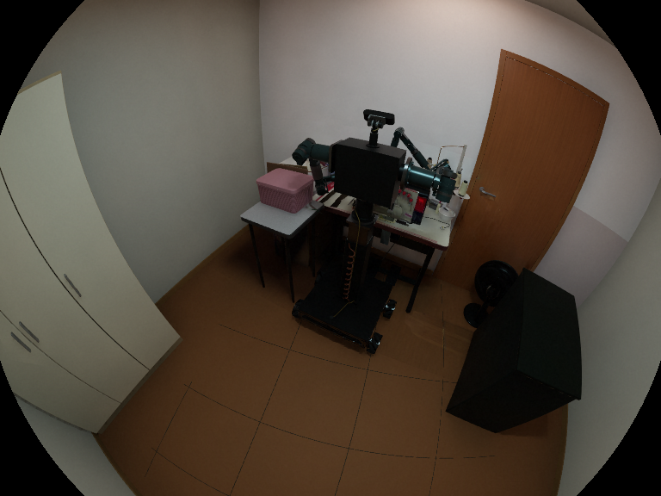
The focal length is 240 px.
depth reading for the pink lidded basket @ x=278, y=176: 167cm
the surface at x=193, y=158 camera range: 173cm
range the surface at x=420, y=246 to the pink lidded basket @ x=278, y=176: 128cm
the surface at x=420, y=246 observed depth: 195cm
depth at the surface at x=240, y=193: 245cm
